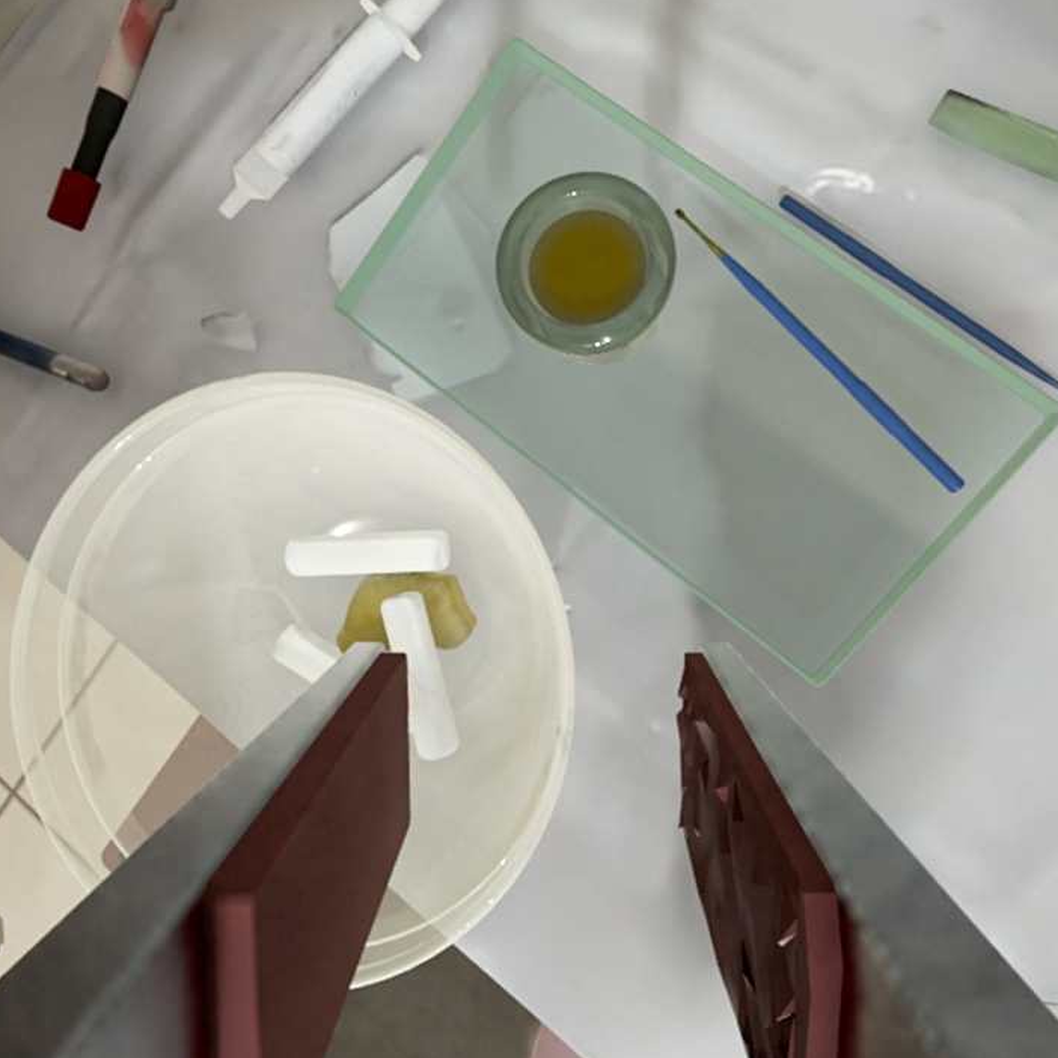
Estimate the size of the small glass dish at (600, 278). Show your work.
Physical size ≈ 3.6 cm
Edges: (547, 346), (629, 181)
Size in the image = √((629 − 547)² + (346 − 181)²) = 184 px
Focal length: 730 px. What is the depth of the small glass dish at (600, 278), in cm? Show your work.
Depth = focal length × physical size ÷ size in the image = 730 × 3.6 ÷ 184 = 14.3 cm
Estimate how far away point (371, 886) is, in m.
0.069
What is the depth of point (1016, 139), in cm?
16.6
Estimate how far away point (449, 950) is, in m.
0.386
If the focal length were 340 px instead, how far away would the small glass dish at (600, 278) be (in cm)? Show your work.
Depth = focal length × physical size ÷ size in the image = 340 × 3.6 ÷ 184 = 6.7 cm
